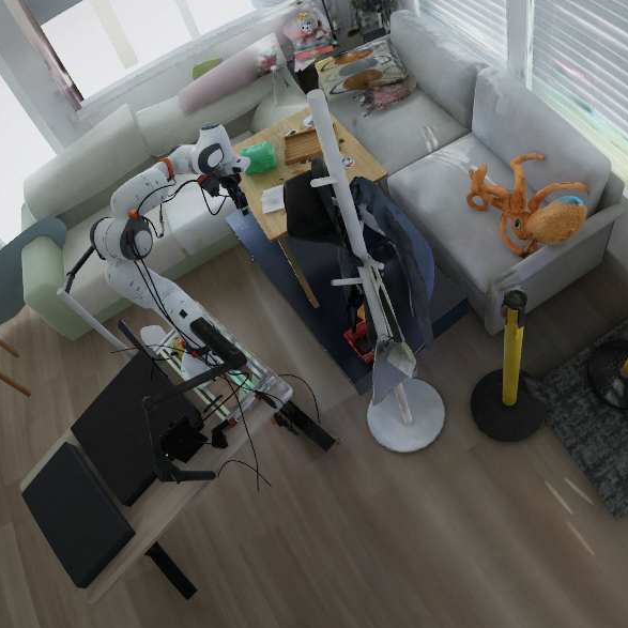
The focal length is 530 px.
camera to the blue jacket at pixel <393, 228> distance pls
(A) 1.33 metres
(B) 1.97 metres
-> A
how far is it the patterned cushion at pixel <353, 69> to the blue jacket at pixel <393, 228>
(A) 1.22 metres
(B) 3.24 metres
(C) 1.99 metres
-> C
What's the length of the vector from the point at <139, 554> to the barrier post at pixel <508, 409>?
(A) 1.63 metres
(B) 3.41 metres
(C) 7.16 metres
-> A
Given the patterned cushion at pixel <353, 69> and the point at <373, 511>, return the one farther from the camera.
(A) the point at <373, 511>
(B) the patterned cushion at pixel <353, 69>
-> B
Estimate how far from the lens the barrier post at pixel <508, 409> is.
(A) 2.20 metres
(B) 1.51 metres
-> A
